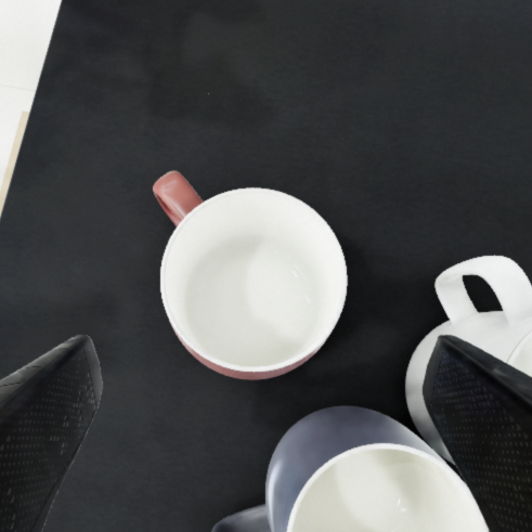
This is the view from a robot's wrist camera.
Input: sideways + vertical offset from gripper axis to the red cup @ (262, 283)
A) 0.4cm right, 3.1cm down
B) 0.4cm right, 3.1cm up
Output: A
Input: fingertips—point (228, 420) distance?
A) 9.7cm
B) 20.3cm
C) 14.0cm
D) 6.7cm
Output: C
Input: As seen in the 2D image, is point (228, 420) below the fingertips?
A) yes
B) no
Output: A
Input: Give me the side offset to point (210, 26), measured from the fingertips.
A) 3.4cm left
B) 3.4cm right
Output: A
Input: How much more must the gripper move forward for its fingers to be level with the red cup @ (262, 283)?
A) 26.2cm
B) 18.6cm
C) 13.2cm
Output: C
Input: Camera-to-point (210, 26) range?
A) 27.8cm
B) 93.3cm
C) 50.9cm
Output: A
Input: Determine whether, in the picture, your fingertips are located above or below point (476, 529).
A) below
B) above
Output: B
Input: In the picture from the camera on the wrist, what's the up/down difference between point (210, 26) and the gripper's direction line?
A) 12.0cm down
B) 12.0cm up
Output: B
